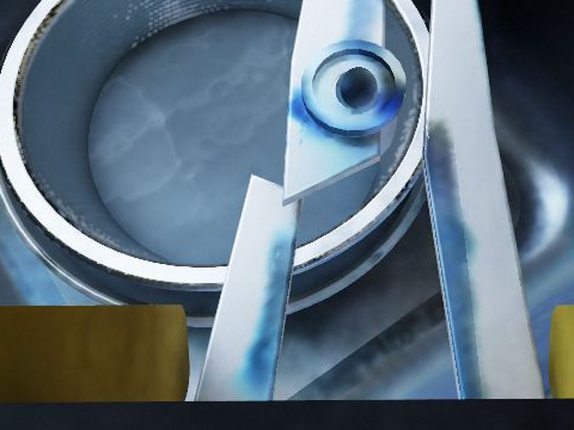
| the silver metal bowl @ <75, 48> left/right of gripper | Left. |
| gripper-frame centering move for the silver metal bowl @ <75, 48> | 142 millimeters to the left, 53 millimeters up. |
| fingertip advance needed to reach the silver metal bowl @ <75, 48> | 214 millimeters. |
